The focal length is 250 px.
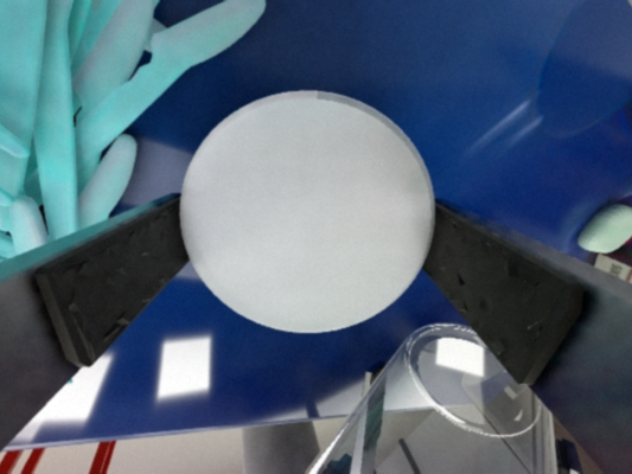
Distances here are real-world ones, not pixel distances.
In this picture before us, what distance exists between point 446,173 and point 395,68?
72mm

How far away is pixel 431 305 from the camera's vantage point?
231mm

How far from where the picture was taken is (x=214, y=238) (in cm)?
7.9

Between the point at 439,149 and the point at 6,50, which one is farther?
the point at 439,149

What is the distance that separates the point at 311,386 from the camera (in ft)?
0.786

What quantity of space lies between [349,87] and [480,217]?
87 millimetres

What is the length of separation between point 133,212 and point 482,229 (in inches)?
3.46

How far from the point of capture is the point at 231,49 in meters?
0.097

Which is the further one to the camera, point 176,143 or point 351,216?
point 176,143

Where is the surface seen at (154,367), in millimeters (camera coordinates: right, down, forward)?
(-114, 92, 167)

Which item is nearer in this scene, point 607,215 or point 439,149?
point 439,149

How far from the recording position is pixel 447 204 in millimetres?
80

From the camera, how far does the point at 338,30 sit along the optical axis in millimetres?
106

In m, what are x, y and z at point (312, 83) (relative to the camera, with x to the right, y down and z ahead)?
(-0.002, -0.069, 0.113)

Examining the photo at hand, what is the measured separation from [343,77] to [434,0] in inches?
1.94

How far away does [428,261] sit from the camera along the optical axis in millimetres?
84

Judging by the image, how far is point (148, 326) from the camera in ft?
0.488
